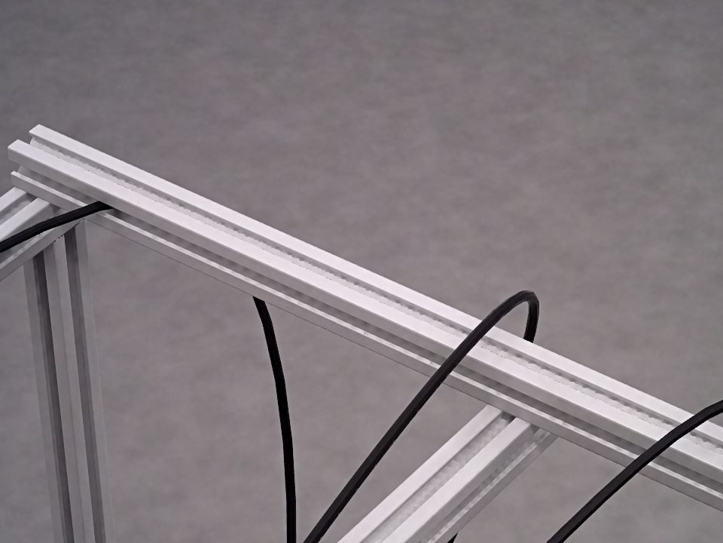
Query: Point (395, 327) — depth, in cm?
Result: 120 centimetres
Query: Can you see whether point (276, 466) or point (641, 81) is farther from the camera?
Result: point (641, 81)
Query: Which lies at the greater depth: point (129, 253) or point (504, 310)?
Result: point (129, 253)
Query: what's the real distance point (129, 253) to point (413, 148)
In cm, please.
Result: 25 centimetres
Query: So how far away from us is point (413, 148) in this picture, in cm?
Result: 250 centimetres
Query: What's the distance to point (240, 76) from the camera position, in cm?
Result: 259 centimetres
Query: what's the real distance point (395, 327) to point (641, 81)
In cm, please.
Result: 140 centimetres
